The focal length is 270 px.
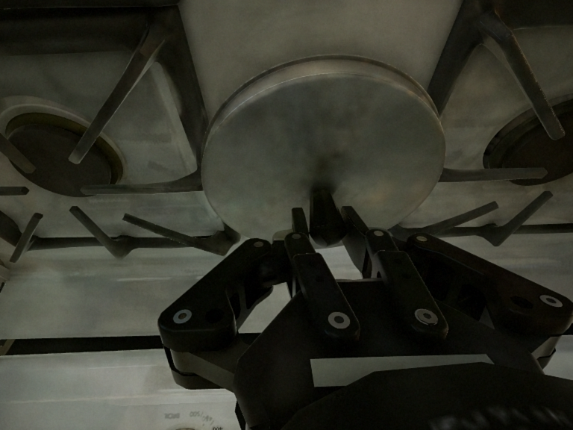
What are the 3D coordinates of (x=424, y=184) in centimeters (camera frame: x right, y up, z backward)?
(9.0, 2.0, -17.4)

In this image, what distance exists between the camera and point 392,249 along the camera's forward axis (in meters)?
0.115

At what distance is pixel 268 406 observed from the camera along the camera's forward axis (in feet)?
0.196

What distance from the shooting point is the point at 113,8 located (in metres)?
0.136

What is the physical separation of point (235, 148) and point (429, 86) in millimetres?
130

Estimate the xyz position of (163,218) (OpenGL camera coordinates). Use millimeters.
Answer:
(-135, -4, -290)

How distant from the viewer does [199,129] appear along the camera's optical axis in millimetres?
190

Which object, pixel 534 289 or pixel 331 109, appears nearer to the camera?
pixel 534 289

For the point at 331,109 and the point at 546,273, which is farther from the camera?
the point at 546,273

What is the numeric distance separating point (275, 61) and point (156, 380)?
275 millimetres

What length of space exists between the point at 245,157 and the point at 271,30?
2.75 inches

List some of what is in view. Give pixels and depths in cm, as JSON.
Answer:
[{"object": "grate", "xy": [27, 32], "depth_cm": 14.1}]

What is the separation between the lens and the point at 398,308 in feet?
0.267

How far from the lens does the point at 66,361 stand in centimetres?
24.7

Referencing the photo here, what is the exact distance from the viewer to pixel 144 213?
28.9 cm

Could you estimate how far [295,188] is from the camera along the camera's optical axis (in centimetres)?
16.9

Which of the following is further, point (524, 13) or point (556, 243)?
point (556, 243)

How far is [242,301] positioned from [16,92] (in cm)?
22.5
